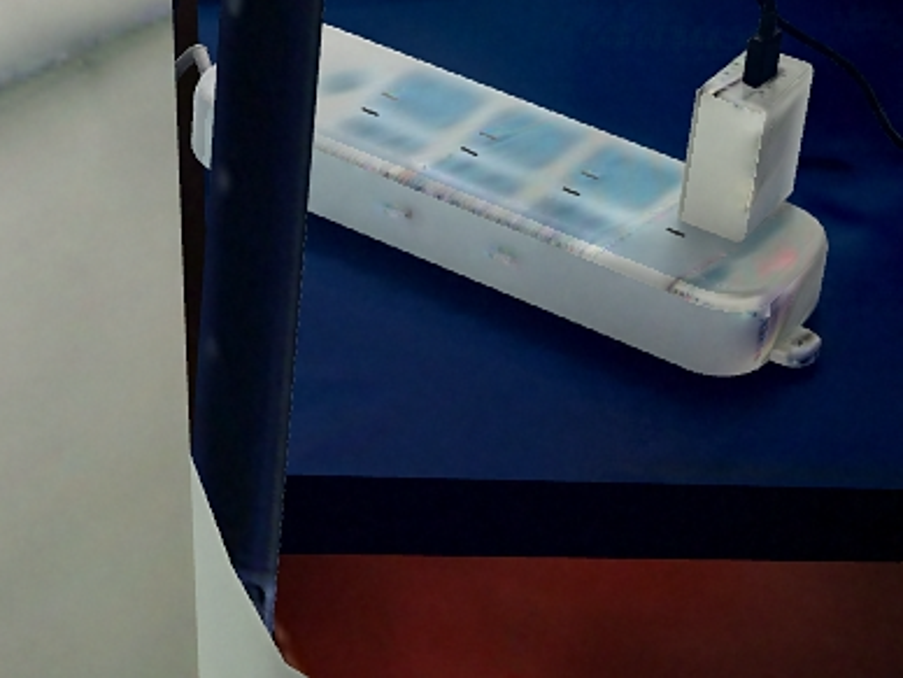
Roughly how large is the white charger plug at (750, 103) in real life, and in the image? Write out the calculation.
Actual size ≈ 8.2 cm
Opposite edges: (727, 237), (767, 12)
Size in pixels = sqrt((767 - 727)^2 + (237 - 12)^2) = 229 px
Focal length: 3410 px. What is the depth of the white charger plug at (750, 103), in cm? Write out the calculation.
Depth = focal length * actual size / size in pixels = 3410 * 8.2 / 229 = 122.1 cm
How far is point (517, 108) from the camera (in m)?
1.262
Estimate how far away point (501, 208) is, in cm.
120.5
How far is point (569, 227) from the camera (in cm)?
119.7
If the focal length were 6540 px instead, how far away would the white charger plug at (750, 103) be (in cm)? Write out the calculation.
Depth = focal length * actual size / size in pixels = 6540 * 8.2 / 229 = 234.2 cm
